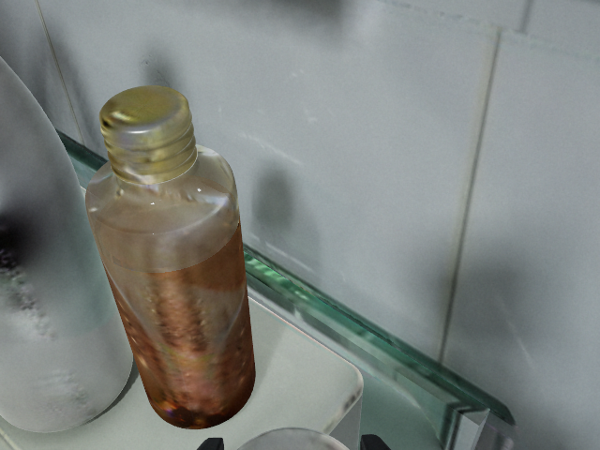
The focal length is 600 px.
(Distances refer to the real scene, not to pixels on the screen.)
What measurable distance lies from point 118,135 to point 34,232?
0.048 meters

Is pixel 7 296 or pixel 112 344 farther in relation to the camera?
pixel 112 344

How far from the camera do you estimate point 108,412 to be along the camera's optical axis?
26.1cm

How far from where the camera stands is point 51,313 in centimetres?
20.7

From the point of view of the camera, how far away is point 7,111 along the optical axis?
174 mm

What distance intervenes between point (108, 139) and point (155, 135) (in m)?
0.014

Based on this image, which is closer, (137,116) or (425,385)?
(137,116)

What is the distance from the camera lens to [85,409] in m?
0.247

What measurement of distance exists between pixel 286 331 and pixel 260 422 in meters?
0.047

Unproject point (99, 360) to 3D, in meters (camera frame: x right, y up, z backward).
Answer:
(-0.079, -0.054, -0.239)

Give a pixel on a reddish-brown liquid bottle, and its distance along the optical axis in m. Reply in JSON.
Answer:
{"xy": [203, 369], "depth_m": 0.222}

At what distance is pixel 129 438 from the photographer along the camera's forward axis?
0.252 meters

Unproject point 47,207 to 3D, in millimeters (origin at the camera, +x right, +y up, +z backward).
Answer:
(-79, 5, -189)

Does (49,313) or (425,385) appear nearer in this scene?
(49,313)

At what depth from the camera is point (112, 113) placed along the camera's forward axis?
16.9 cm

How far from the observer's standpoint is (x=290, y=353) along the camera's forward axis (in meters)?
0.276

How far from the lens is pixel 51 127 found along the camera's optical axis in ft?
0.642

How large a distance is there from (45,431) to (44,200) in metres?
0.114
